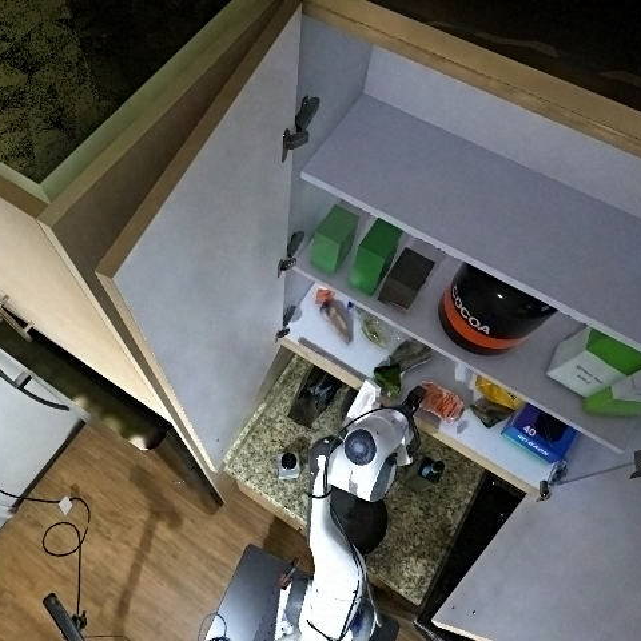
<question>I'm wondering whether the dark carton at pixel (395, 294) is less wide than 4 centimeters.
(A) No (B) Yes</question>
<answer>(A) No</answer>
<question>How long is the dark carton at pixel (395, 294), measured along its longest visible side?
(A) 13.2 centimeters (B) 27.0 centimeters</question>
<answer>(A) 13.2 centimeters</answer>
<question>Which is nearer in depth, the dark carton at pixel (395, 294) or the cabinet door at pixel (208, 322)?
(A) the dark carton (B) the cabinet door</question>
<answer>(B) the cabinet door</answer>
